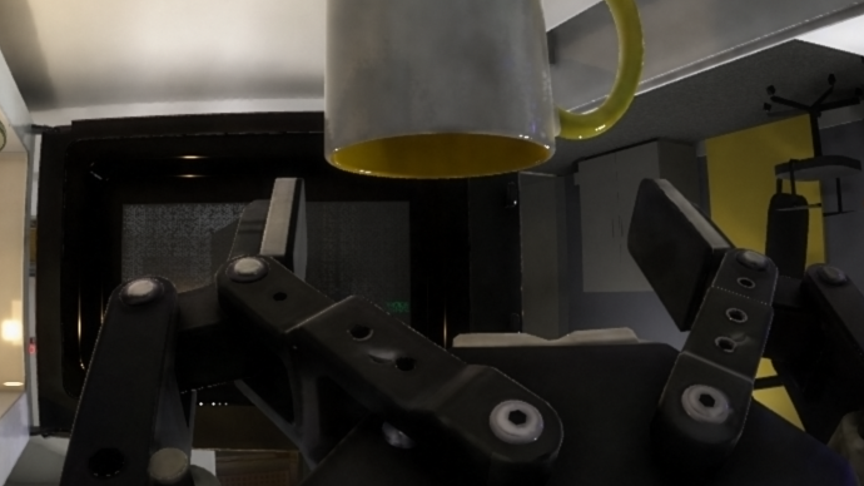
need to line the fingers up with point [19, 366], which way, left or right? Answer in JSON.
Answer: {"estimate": "left"}
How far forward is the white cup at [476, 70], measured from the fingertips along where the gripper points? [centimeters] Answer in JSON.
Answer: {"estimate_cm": 3.4}
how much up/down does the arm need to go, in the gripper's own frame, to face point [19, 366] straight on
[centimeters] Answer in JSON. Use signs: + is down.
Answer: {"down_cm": 21.1}
